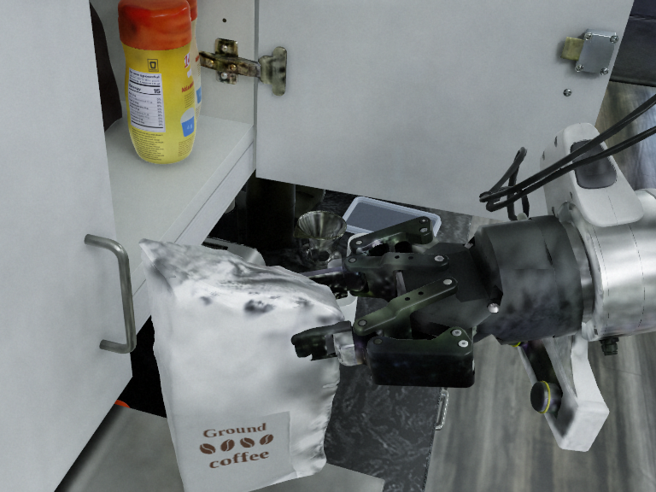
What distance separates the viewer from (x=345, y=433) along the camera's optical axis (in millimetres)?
1180

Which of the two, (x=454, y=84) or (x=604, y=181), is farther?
(x=454, y=84)

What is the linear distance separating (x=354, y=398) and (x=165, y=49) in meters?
0.730

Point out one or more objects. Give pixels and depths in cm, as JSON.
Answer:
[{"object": "cone filter", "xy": [319, 224], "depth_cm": 156.4}, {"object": "yellow creamer bottle", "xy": [156, 99], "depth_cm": 75.0}]

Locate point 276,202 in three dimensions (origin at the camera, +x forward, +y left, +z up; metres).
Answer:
(1.502, 0.109, 0.092)

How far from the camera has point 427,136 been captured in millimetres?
854

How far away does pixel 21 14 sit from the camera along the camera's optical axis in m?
0.385

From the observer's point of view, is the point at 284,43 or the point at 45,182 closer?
the point at 45,182

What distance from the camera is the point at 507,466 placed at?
222.3 centimetres

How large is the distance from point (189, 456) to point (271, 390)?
78 mm

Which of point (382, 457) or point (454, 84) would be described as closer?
point (454, 84)

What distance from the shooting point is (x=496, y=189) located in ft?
1.577

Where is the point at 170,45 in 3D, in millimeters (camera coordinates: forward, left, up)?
(722, 159, 203)

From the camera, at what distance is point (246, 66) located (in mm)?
842

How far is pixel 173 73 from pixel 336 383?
0.430 m

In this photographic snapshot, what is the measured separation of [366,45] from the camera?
2.656ft

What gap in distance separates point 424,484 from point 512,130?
1.920ft

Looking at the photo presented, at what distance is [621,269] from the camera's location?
1.318ft
